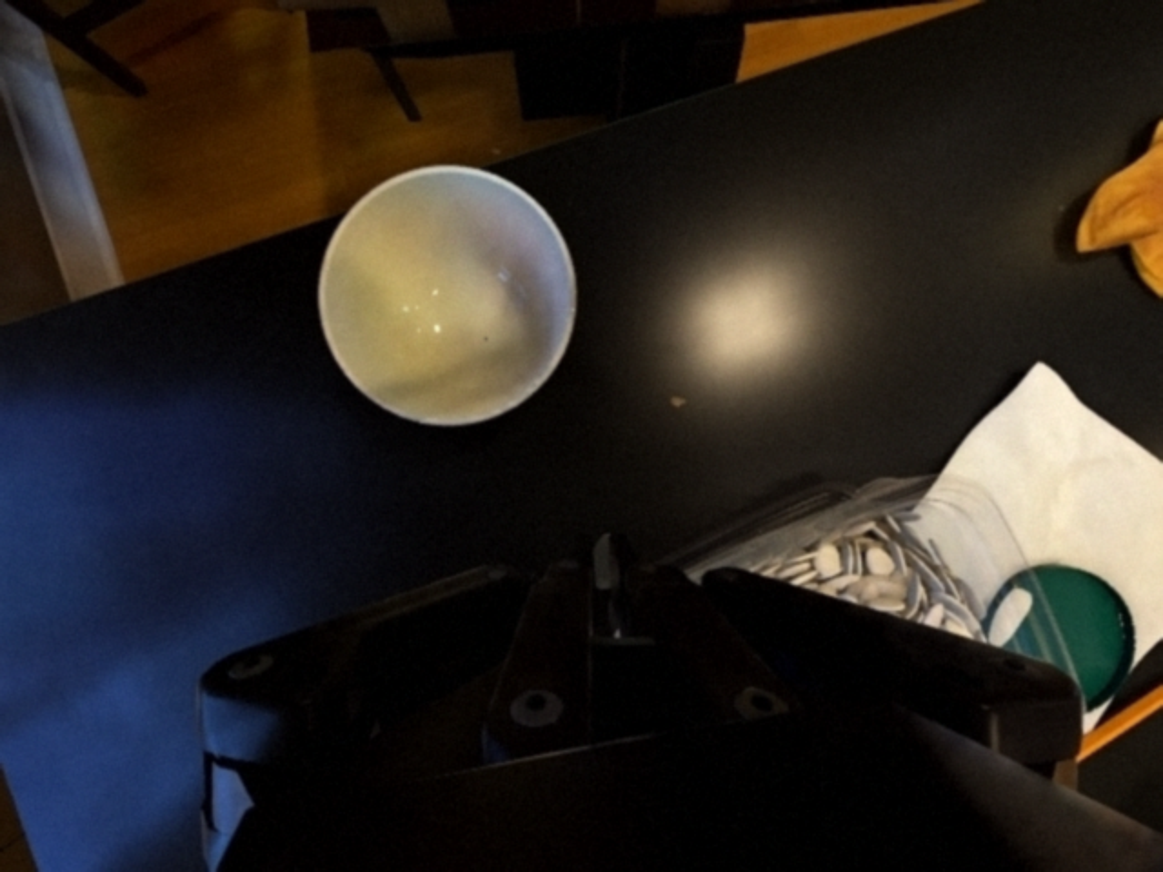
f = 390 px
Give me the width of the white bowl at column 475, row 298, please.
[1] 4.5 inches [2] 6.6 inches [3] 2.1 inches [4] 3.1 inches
[1]
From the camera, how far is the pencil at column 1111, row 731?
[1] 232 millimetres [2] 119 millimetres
[1]
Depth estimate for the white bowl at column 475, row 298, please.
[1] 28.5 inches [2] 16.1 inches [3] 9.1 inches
[3]
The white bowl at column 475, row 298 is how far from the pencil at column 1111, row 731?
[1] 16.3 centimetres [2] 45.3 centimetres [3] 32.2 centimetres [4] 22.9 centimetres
[2]
